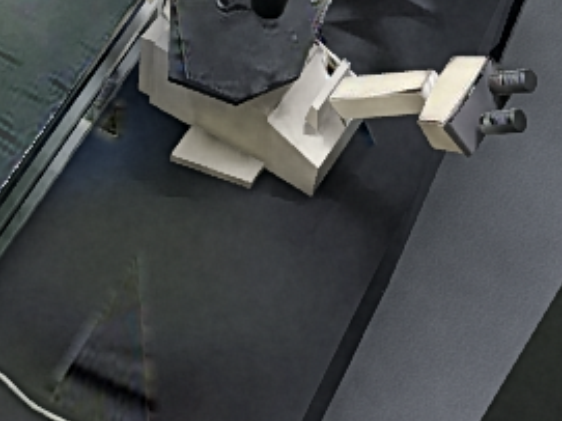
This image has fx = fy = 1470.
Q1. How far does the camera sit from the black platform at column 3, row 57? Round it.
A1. About 1.9 m.

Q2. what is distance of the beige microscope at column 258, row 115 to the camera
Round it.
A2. About 1.9 m.

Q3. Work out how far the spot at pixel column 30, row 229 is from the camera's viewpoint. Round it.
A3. About 1.9 m.

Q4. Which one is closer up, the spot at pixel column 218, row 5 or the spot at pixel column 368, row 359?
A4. The spot at pixel column 218, row 5.

